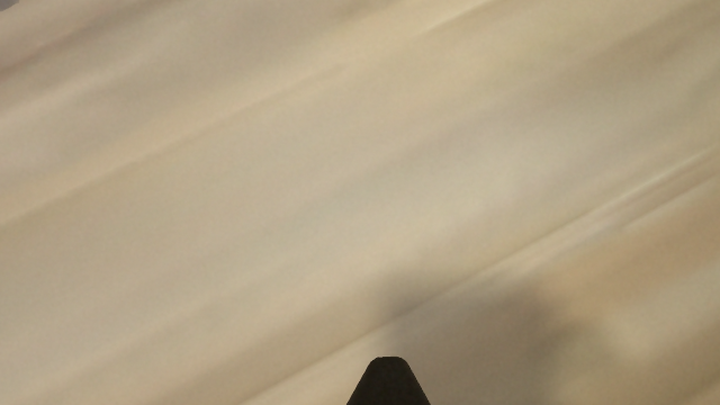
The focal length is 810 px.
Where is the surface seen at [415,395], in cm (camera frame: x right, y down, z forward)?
(0.7, 2.3, 9.5)

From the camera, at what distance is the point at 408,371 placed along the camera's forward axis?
10.4 centimetres

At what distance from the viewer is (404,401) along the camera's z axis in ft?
0.308

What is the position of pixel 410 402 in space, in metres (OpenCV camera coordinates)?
(0.006, 0.023, 0.093)

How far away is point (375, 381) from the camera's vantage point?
0.100m

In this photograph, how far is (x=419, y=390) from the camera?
0.319ft

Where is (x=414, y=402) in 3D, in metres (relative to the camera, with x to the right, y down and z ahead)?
(0.006, 0.023, 0.093)

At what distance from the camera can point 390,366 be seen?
105 mm

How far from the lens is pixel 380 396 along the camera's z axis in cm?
9.5

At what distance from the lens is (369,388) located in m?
0.098

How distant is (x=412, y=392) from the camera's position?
9.7 centimetres

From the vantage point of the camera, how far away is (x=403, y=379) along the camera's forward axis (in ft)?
0.330

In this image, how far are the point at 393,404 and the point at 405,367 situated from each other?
0.042ft
